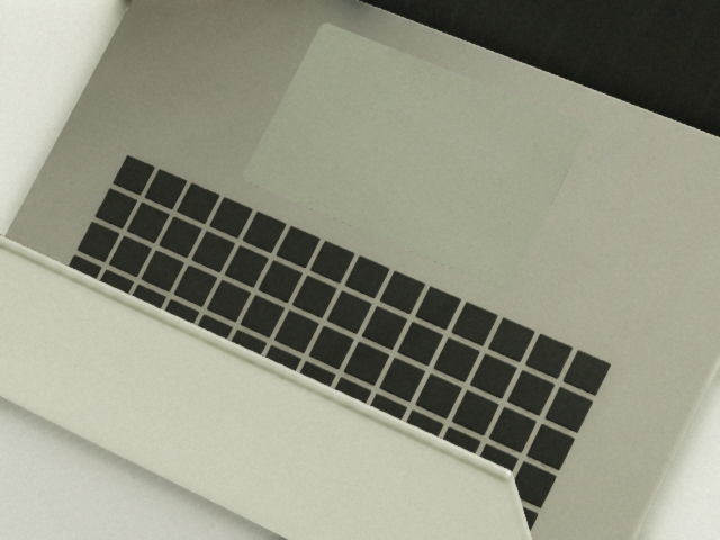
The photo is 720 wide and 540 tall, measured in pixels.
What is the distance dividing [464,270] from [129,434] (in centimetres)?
17.4

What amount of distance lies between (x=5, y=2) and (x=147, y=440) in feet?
0.955

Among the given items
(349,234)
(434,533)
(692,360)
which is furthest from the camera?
(349,234)

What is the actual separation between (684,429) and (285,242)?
0.707 feet

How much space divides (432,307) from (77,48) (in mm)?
252

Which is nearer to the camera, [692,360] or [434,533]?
[434,533]

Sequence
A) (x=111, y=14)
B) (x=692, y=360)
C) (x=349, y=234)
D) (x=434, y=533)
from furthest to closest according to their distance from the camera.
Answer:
1. (x=111, y=14)
2. (x=349, y=234)
3. (x=692, y=360)
4. (x=434, y=533)

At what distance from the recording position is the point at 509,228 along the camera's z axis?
0.996m

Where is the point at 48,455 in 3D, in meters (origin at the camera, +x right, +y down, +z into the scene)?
(-0.153, 0.091, 1.041)

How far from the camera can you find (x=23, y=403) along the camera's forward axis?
1.032 metres

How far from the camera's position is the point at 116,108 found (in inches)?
42.26

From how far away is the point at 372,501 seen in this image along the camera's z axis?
2.771 ft

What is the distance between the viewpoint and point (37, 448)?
104.3 centimetres

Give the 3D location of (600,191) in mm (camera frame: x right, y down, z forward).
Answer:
(113, -37, 989)

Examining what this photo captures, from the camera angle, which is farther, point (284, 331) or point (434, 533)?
point (284, 331)

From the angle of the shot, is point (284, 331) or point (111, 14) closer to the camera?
point (284, 331)

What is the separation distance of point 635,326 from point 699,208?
6.3cm

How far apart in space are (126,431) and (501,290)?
0.186m

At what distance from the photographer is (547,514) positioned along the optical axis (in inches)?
37.42

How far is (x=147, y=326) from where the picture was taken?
0.799 m

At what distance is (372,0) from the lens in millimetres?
1080

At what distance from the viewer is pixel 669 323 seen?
961 millimetres

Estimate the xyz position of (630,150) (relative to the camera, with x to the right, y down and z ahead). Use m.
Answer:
(0.127, -0.056, 0.991)
